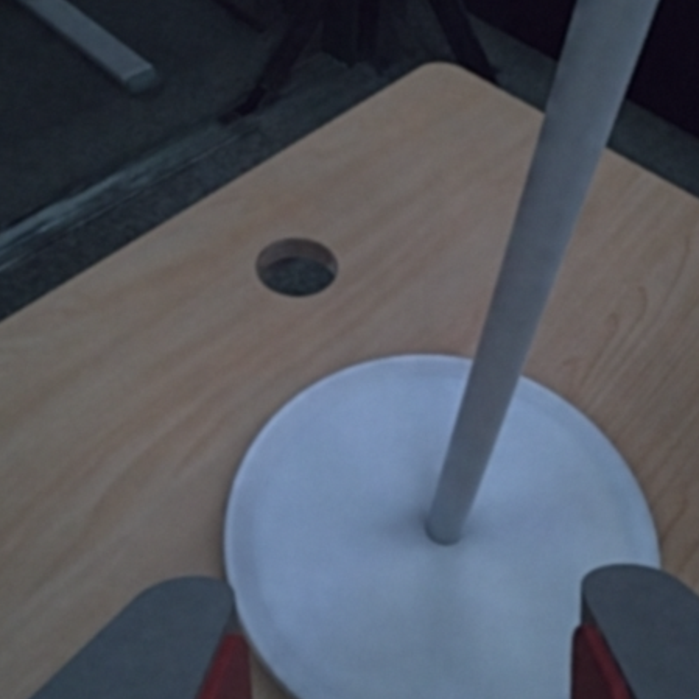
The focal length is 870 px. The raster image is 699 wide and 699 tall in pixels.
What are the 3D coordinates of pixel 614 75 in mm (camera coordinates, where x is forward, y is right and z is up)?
(216, 67, 70)

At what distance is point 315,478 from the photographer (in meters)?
0.431

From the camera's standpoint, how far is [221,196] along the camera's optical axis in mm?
570

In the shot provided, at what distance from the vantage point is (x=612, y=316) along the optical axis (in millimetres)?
524

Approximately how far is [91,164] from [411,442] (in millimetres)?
1210

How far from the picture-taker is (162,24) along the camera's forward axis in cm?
178.1

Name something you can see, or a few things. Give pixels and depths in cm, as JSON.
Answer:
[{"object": "white hook stand", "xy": [386, 500], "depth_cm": 42.4}]

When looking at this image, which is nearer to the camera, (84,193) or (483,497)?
(483,497)

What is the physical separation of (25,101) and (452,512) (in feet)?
4.787

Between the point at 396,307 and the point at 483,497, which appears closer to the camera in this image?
the point at 483,497

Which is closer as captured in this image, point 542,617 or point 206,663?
point 206,663

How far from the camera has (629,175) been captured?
61.0 cm

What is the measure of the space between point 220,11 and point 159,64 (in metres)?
0.228

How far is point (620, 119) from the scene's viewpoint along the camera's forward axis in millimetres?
1678

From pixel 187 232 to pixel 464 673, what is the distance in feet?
1.025

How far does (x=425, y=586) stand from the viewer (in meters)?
0.398

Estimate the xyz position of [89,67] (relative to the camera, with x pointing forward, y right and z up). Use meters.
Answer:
(1.671, -0.496, 0.539)

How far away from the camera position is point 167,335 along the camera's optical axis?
1.625ft
